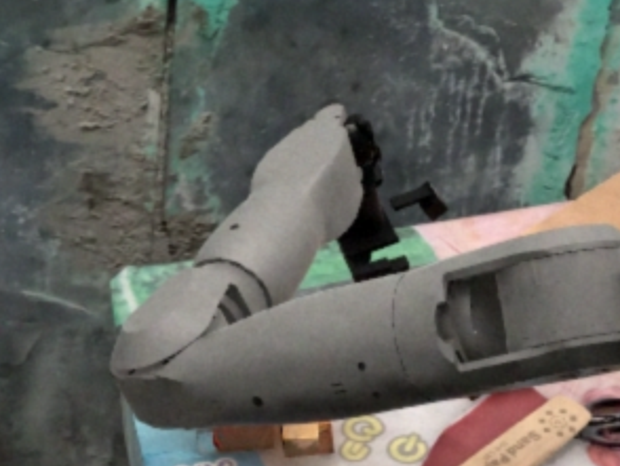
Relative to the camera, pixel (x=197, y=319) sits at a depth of 1.57 metres.
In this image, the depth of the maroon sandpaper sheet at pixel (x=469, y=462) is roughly 1.91 metres.
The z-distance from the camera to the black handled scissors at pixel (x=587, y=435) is 1.97 metres.
